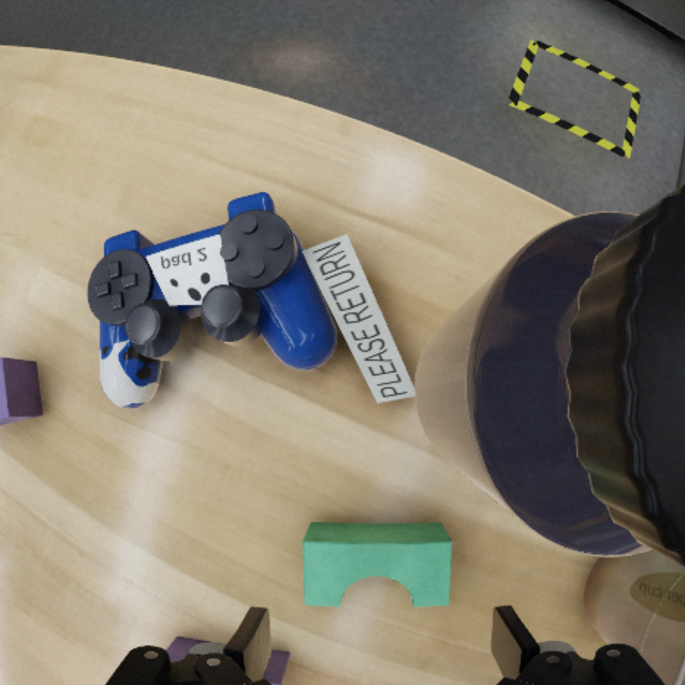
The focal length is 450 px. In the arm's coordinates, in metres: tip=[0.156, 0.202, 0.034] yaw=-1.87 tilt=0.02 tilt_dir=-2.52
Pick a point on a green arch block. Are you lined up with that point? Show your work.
Green arch block: at (324, 556)
Where the gripper would land: (376, 553)
Offset right in the image ≈ -0.026 m
Offset up in the image ≈ 0.012 m
Image right, in the arm's axes = (cos(yaw), sin(yaw)) = (cos(-1.87), sin(-1.87)) = (-0.295, -0.956)
Image up, in the arm's axes = (-sin(yaw), cos(yaw)) = (0.956, -0.295)
Move = offset right × image right + offset up × image up = -0.026 × (-0.295, -0.956) + 0.012 × (0.956, -0.295) = (0.019, 0.021) m
Goal = tip + move = (0.156, 0.202) + (0.019, 0.021) = (0.175, 0.223) m
Length of the move = √(0.019² + 0.021²) = 0.028 m
Lined up (within 0.02 m)? 0.028 ≥ 0.02, so no
